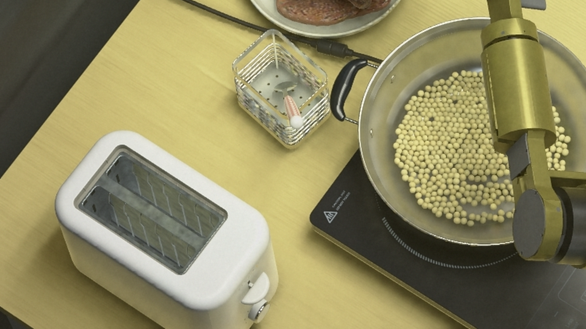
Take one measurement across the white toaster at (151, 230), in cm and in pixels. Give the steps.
Actual span ≈ 26.6 cm
Edges: (68, 176), (269, 307)
Apparent span = √((269 − 68)² + (307 − 176)²) = 240 px
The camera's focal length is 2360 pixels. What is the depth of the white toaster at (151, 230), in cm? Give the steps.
Distance from the camera = focal length × actual span / apparent span = 2360 × 26.6 / 240 = 261.6 cm
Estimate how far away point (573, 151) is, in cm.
266.6
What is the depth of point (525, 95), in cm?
240.4
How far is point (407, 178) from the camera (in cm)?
265.7
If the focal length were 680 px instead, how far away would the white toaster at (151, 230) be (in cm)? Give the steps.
Distance from the camera = focal length × actual span / apparent span = 680 × 26.6 / 240 = 75.4 cm
